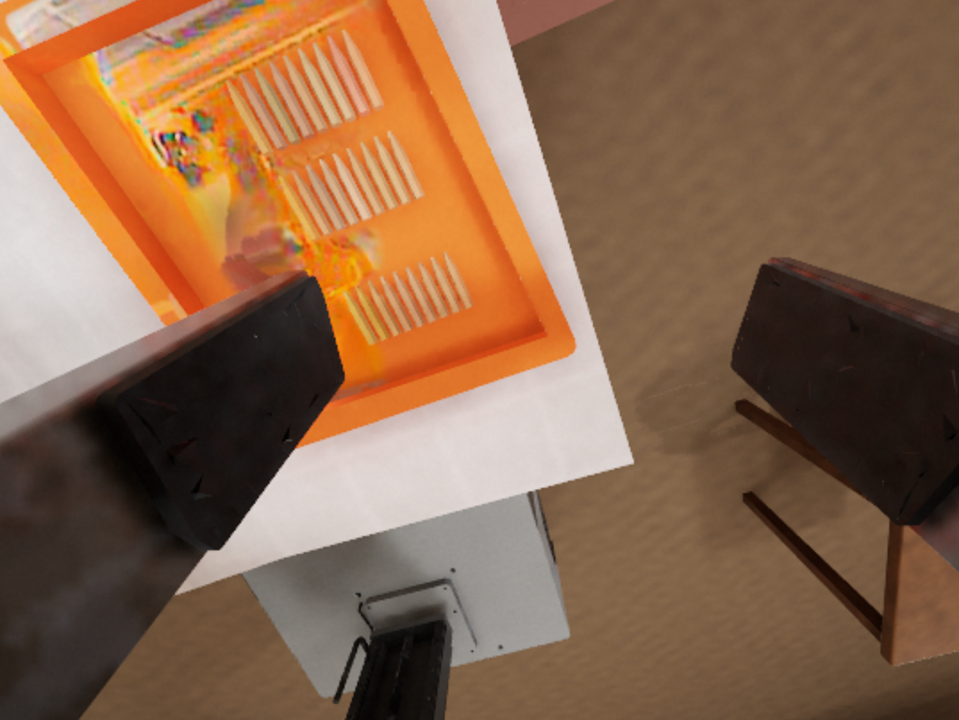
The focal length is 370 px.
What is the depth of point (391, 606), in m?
0.699
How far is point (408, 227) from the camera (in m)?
0.124
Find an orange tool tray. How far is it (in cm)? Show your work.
Position in the image: (81, 79)
Edge pixels: (112, 255), (467, 96)
Apparent span = sqrt((467 - 112)^2 + (255 - 96)^2) = 389 px
Real span: about 11.7 cm
Distance = focal length * real span / apparent span = 370 * 11.7 / 389 = 11.1 cm
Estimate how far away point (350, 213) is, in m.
0.119
